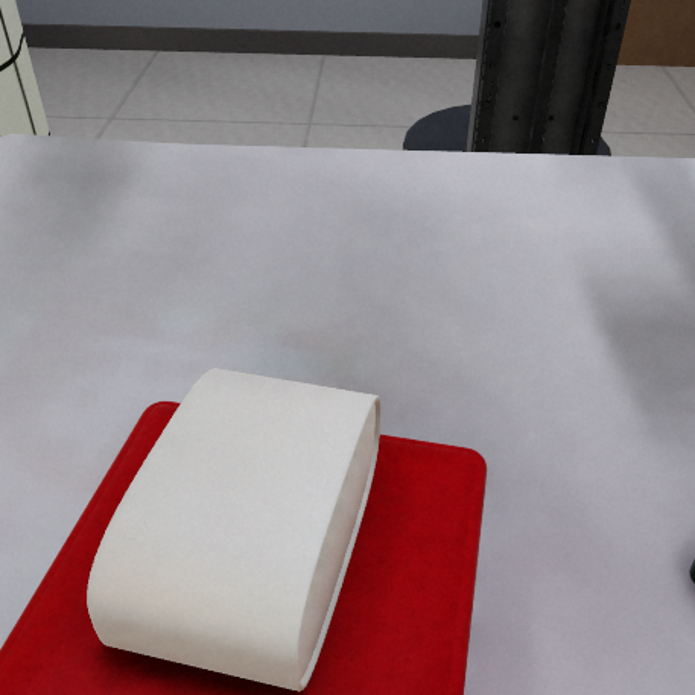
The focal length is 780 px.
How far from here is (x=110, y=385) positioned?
35.5 centimetres

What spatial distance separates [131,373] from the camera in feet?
1.18

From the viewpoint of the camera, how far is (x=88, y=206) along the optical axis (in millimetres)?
477

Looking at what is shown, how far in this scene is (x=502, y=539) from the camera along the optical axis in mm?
289

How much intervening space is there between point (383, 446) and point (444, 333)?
0.572 feet

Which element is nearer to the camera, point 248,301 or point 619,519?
point 619,519

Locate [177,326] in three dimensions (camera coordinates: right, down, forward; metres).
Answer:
(-0.084, -0.010, 0.388)

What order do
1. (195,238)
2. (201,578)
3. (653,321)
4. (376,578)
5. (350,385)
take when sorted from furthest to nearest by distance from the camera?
(195,238), (653,321), (350,385), (376,578), (201,578)

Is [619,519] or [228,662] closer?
[228,662]

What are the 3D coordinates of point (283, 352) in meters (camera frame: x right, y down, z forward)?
(-0.030, 0.002, 0.373)

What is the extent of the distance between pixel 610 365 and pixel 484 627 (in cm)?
15.6

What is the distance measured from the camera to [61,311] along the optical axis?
396mm

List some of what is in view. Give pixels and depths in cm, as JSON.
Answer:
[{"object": "white watch cushion", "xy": [224, 575], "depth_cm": 14.7}]

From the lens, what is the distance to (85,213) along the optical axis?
1.542 ft

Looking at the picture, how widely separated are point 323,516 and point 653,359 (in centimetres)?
26.4

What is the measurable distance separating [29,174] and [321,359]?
262mm

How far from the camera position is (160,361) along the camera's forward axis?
14.48 inches

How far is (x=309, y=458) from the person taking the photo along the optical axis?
0.17m
